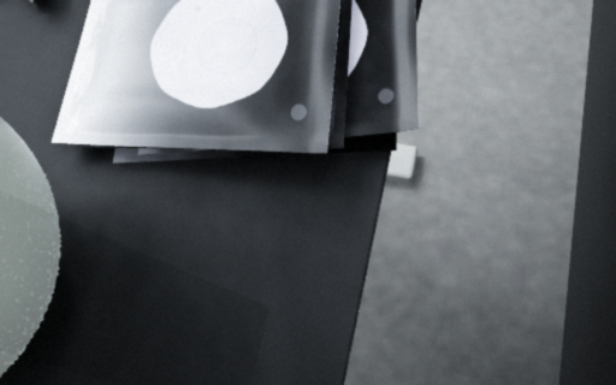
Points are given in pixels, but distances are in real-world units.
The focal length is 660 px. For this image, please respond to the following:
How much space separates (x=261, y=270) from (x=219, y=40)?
0.453 ft

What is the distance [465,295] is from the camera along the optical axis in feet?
3.82

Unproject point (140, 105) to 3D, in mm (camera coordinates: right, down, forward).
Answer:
(-98, -51, 385)

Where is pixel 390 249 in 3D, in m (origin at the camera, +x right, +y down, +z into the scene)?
(0.151, 0.105, 1.211)

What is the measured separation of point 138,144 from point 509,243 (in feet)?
3.10

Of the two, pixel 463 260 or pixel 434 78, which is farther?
pixel 434 78

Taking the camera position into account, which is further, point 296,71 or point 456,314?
point 456,314

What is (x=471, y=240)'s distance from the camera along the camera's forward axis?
1203 millimetres

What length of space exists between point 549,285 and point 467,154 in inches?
11.27

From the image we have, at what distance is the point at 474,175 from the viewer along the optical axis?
1252 millimetres

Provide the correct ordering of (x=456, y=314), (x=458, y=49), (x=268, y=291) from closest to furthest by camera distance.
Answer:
(x=268, y=291)
(x=456, y=314)
(x=458, y=49)

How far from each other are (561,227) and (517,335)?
21.5cm

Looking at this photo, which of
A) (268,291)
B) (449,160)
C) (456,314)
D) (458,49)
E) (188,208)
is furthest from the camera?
(458,49)

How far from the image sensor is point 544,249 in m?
1.18

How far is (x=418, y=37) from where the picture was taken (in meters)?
1.39

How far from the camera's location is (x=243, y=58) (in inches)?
15.07

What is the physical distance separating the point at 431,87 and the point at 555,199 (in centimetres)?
32.7

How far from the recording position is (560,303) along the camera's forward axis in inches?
44.98

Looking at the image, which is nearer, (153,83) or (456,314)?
(153,83)

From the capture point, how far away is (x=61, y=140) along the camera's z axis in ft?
1.28

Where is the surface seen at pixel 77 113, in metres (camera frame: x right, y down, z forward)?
(-0.137, -0.047, 0.394)

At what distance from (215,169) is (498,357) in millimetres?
872

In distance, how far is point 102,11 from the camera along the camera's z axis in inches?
16.66
